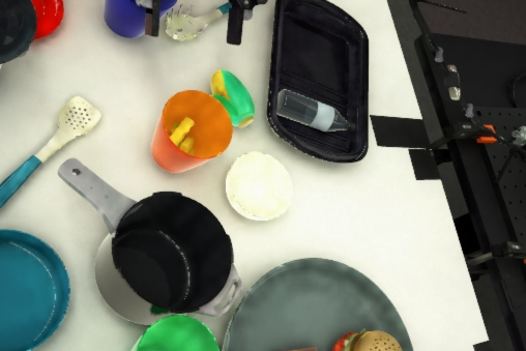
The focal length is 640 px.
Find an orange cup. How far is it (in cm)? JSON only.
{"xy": [208, 112], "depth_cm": 70.0}
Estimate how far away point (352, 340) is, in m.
0.710
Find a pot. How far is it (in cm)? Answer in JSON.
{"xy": [142, 257], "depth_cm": 65.9}
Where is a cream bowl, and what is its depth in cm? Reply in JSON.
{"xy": [265, 191], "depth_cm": 76.8}
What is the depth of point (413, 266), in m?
0.857
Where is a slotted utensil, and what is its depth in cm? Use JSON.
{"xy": [49, 149], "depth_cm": 64.1}
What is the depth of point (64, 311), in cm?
57.6
